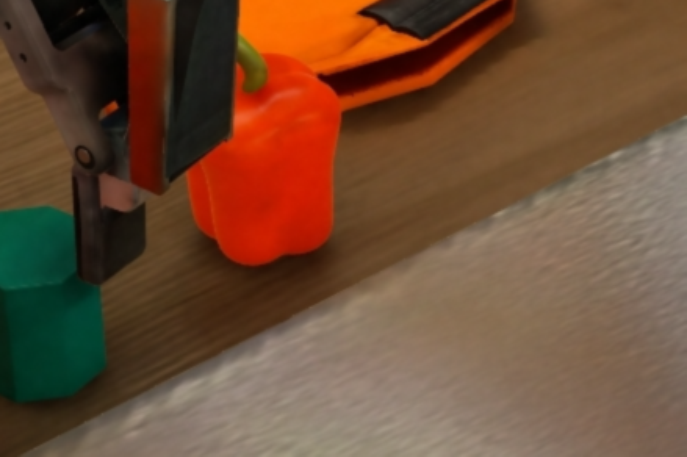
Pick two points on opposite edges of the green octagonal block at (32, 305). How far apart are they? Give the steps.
True size: about 5.4 cm
Edges: (21, 208), (44, 399)
Size in the image = sqrt((44 - 21)^2 + (399 - 208)^2) = 192 px
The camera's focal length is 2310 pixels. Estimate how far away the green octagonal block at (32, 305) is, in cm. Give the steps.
Distance from the camera = focal length * true size / size in the image = 2310 * 5.4 / 192 = 65.0 cm
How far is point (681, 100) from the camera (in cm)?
76.5
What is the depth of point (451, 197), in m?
0.721
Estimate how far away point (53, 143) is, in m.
0.751
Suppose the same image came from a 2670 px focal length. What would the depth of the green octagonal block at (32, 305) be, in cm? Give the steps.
Distance from the camera = focal length * true size / size in the image = 2670 * 5.4 / 192 = 75.1 cm
